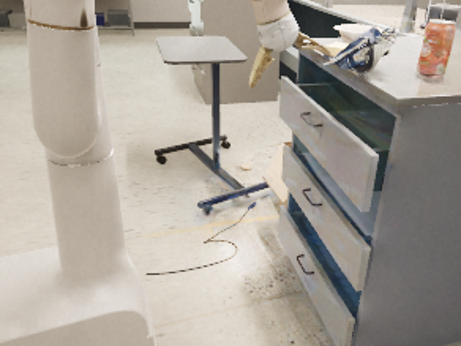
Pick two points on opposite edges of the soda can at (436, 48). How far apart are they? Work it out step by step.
Actual span ≈ 6.6 cm
Endpoints: (421, 45), (451, 51)
Apparent span = √((451 − 421)² + (51 − 45)²) = 31 px
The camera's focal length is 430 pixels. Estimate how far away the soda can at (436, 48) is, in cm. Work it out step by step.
Depth = focal length × actual span ÷ apparent span = 430 × 6.6 ÷ 31 = 91.5 cm
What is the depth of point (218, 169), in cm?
226.4
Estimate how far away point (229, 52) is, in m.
2.068
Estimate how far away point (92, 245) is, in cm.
111.2
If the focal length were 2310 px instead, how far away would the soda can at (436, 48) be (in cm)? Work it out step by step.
Depth = focal length × actual span ÷ apparent span = 2310 × 6.6 ÷ 31 = 491.8 cm
